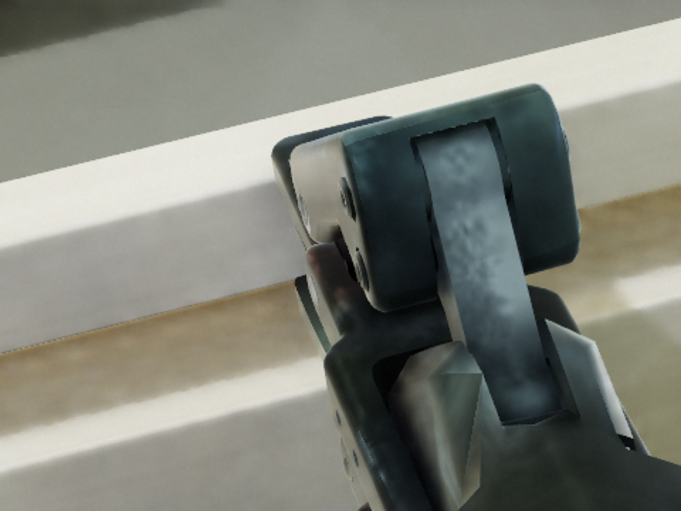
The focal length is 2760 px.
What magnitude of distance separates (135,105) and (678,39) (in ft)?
0.863

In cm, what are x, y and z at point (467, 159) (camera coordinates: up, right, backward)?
(1.2, 1.5, -33.6)

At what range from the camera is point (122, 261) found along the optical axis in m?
0.443

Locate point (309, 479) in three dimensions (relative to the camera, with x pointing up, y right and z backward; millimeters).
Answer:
(-38, -5, -475)

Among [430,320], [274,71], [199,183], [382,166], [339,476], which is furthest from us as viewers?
[274,71]

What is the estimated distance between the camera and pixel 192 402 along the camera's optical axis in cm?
46.6

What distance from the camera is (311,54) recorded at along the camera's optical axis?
70.8 cm

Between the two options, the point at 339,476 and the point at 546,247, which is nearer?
the point at 546,247

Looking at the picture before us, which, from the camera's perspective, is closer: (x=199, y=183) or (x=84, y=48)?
(x=199, y=183)

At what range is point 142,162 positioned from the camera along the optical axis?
0.450m

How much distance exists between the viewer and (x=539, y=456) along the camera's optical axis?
0.326 m

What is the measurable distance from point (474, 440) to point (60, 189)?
0.136m

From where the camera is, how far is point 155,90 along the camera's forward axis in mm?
705

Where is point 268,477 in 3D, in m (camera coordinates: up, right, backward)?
(-0.038, -0.012, -0.472)

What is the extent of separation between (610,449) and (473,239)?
32 mm

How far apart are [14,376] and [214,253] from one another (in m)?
0.044

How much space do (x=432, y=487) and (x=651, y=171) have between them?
120 millimetres

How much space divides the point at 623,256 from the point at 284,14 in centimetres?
26.6

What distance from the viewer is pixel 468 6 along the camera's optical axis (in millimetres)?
716

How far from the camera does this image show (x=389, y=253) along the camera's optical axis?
33.8cm

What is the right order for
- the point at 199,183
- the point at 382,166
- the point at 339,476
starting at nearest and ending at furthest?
the point at 382,166
the point at 199,183
the point at 339,476

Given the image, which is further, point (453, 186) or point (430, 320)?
point (430, 320)

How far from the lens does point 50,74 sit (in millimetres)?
721
